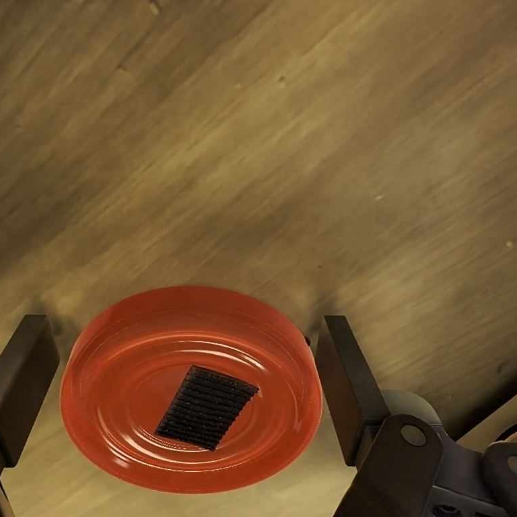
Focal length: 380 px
Input: For my lab report, what is the width of the red round lid located at 176,390 (cm)? Digits only.
Output: 8.4
Input: What's the distance to the red round lid located at 176,390 from the camera position (cm)? Digits only.
Output: 13.1
